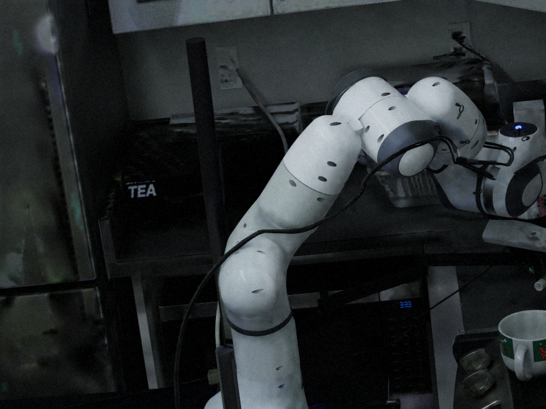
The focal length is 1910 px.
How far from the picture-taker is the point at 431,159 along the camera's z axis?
10.256ft

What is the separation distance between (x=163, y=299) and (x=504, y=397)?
1.140 meters

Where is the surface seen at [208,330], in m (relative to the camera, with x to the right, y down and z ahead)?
(-0.147, 0.287, 4.326)

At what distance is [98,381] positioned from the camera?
13.571 ft

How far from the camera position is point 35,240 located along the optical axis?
13.157ft

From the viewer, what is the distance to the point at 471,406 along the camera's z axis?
11.366 feet

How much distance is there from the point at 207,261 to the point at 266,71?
2.166 feet

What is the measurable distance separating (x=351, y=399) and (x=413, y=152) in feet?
2.129

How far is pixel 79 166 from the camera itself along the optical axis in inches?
156.13

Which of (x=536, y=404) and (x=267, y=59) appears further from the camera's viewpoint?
(x=267, y=59)

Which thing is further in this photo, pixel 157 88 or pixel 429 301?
pixel 157 88

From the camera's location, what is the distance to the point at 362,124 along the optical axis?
3.128m

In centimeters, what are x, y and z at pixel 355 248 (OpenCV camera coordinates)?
(18.0, 9.7, 414.9)

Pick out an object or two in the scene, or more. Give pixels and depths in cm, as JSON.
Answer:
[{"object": "stove knob", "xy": [478, 379], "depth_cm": 347.9}]

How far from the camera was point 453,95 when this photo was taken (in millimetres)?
3175

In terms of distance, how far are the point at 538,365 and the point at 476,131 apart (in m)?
0.473

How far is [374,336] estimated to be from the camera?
4318mm

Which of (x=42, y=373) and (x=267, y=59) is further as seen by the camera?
(x=267, y=59)
